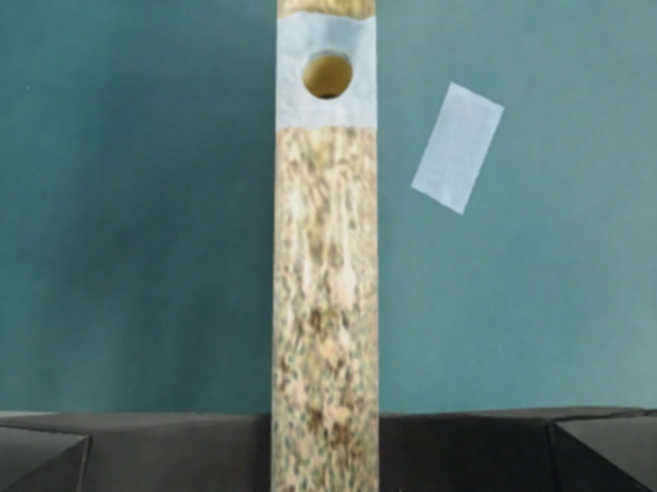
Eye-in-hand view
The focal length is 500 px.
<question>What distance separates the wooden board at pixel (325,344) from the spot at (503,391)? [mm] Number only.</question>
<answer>90</answer>
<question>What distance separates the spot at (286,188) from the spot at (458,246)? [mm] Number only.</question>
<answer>83</answer>
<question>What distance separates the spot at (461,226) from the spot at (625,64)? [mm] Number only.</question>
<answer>70</answer>
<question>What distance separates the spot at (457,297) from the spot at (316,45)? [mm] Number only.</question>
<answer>90</answer>
